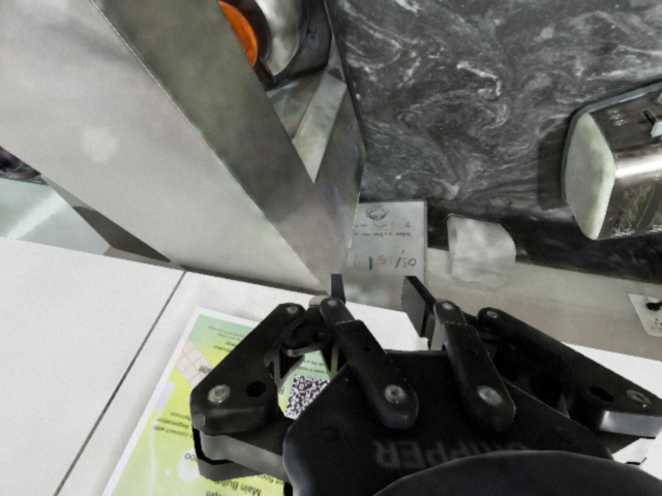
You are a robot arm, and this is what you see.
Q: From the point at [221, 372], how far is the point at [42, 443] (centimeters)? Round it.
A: I get 36 cm.
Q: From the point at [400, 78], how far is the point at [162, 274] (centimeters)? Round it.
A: I get 56 cm.
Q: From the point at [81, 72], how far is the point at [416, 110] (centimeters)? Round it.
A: I get 56 cm.
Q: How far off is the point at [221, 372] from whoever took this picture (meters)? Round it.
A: Estimated at 0.08 m.
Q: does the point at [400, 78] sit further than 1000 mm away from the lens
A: No
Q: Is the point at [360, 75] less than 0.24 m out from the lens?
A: No
